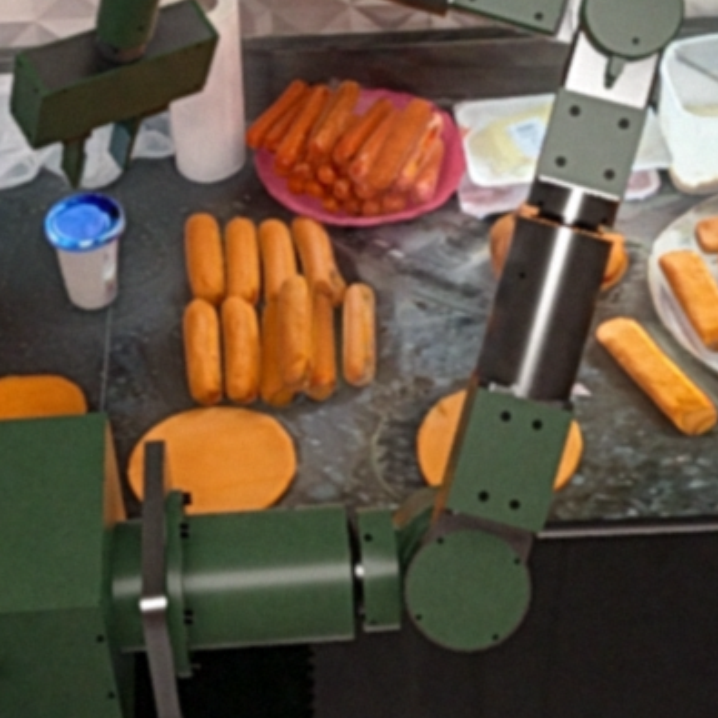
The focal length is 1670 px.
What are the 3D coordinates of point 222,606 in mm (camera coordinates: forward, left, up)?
(1140, 92, -166)

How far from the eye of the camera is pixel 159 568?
1097mm

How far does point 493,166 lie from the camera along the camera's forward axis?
172.8cm

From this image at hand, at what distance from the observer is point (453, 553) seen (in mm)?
1123

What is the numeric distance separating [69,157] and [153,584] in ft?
1.334

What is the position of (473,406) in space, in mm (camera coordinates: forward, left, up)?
(1089, -74, -30)

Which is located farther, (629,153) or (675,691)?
(675,691)

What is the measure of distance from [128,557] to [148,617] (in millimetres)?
71

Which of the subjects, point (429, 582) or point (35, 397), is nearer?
point (429, 582)

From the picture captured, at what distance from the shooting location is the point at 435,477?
1.492 m

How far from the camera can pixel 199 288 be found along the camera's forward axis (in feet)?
5.337

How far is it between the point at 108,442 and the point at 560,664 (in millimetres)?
649

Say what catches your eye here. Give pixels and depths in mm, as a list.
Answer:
- long orange dough roll (689, 409): 1520 mm

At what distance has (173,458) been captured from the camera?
150.6cm

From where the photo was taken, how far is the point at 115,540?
3.780ft

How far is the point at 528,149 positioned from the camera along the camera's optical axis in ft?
5.720

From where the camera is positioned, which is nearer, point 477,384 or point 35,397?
point 477,384

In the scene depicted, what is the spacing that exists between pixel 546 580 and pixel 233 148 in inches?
22.13
